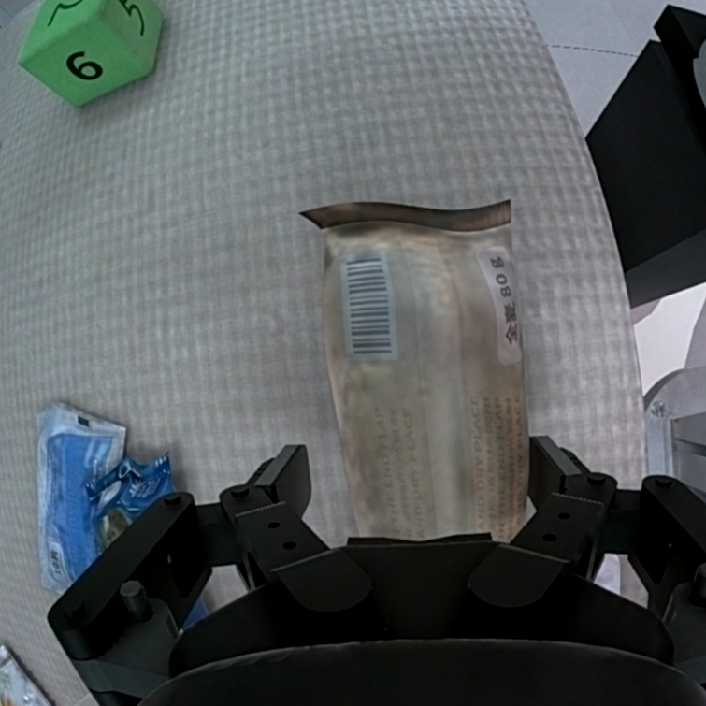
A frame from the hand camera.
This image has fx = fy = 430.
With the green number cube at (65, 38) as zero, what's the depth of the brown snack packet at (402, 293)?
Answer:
-1.7 inches
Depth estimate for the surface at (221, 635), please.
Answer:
2.2 inches
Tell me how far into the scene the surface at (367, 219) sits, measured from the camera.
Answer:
5.9 inches
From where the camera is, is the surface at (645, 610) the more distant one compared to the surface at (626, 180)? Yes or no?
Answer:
no
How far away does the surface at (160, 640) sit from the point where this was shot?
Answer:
2.4 inches
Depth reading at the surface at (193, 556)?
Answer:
4.0 inches
